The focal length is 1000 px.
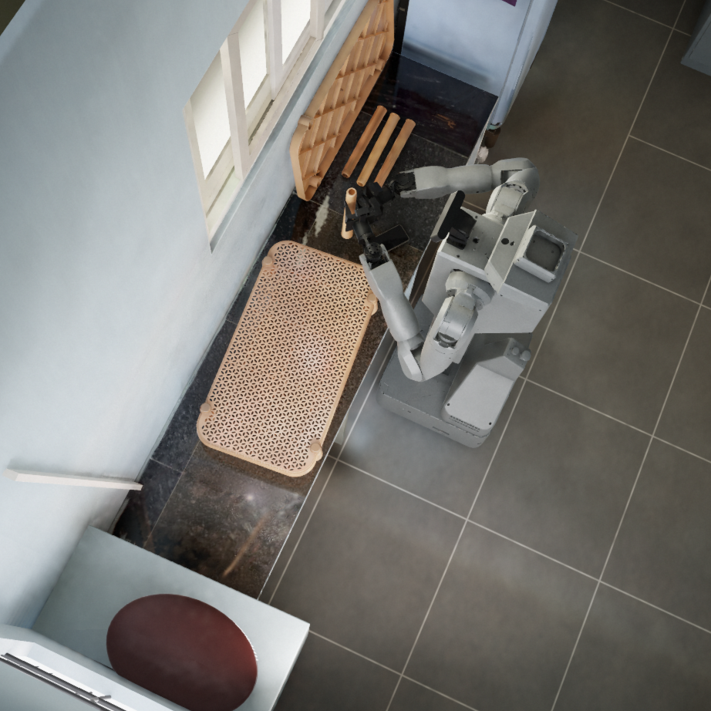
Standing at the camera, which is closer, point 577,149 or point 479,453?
point 479,453

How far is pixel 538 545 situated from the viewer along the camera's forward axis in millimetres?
4200

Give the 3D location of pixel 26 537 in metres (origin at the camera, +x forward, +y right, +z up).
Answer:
(2.720, -0.884, -0.490)

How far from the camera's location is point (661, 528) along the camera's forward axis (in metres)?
4.249

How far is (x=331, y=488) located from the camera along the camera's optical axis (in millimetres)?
4228

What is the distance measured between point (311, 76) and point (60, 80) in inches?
70.33

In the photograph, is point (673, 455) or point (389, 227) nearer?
point (389, 227)

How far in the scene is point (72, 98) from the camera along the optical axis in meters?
1.858

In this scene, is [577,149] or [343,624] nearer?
[343,624]

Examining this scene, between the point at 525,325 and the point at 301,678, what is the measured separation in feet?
5.683

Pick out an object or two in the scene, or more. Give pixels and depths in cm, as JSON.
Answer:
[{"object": "orange-tan rectangular panel", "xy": [337, 104], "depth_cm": 389.6}, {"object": "maroon oval dome", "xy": [206, 680], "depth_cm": 291.1}]

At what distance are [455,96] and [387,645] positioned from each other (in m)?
2.254

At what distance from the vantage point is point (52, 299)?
2181 millimetres

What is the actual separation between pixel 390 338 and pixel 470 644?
133.2 centimetres

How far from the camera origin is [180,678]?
114.43 inches

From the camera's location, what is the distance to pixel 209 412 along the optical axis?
354.0cm

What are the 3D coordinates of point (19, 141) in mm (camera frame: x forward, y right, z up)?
(1745, -582, 371)

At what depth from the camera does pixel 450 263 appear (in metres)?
3.112
